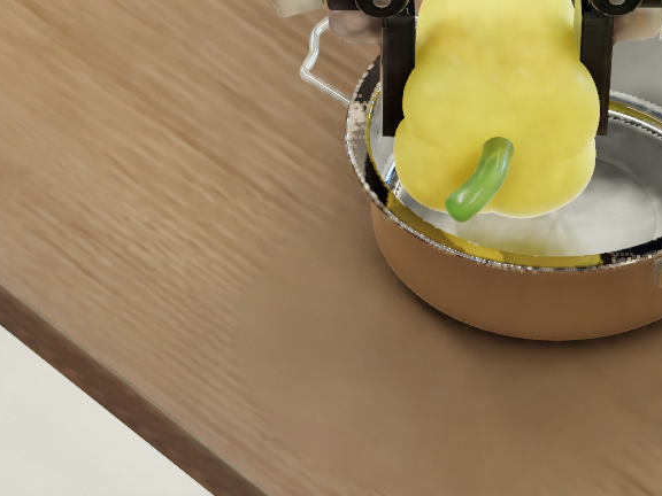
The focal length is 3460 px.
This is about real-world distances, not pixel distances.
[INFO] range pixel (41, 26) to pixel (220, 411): 148 mm
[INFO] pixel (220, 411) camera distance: 790 mm
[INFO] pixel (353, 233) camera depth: 831 mm
